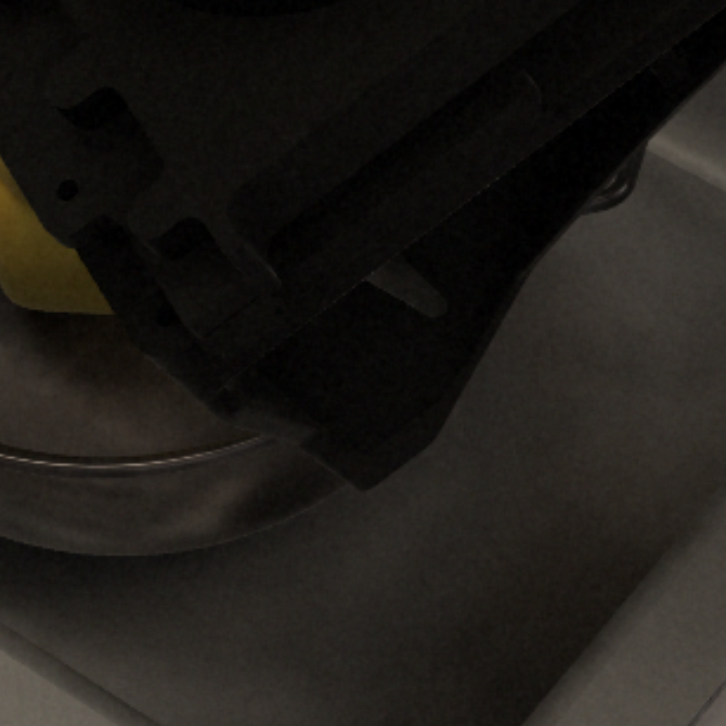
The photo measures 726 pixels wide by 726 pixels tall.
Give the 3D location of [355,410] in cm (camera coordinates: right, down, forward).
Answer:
(-0.1, 0.6, 46.8)

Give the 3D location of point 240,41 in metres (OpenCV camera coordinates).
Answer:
(-0.013, -0.033, 0.396)

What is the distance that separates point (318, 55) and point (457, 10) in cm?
1.5

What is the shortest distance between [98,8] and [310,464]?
0.118 metres

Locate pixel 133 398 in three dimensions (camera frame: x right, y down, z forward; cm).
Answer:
(-3.2, 0.5, 53.4)

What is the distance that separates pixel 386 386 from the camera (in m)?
0.468

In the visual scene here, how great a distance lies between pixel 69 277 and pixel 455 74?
0.137 m

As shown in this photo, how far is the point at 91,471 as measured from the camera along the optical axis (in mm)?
491

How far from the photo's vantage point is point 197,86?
1.300 feet

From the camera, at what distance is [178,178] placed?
393 mm

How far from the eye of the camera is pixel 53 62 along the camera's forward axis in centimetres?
41.2

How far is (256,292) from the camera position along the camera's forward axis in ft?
1.291

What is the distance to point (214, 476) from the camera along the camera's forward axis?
0.503 metres

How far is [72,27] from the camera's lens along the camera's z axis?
0.413m

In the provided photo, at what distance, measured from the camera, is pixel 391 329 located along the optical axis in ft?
1.502
